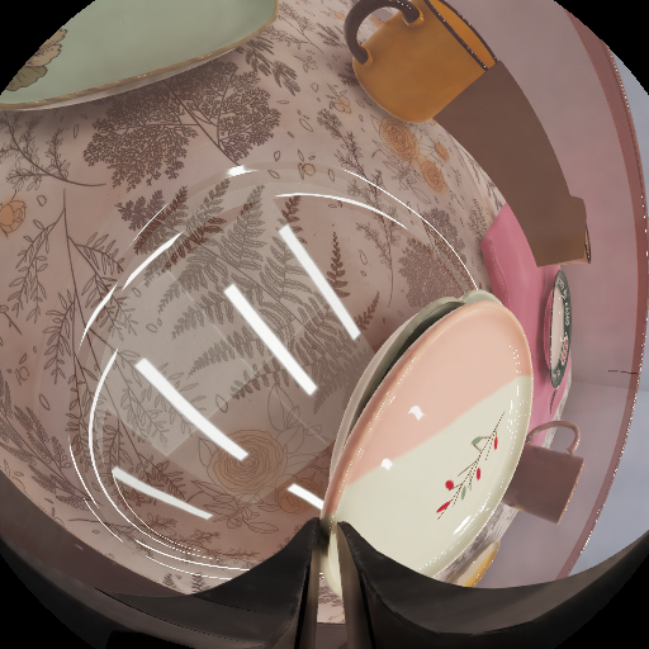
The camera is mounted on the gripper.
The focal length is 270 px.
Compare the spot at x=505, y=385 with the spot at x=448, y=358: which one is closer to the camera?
the spot at x=448, y=358

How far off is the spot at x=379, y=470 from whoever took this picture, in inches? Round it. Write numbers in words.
four inches

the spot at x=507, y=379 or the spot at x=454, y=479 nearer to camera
the spot at x=454, y=479

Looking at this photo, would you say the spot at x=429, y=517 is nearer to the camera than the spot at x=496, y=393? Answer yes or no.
yes

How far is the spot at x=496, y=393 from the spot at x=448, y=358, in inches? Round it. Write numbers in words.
three inches

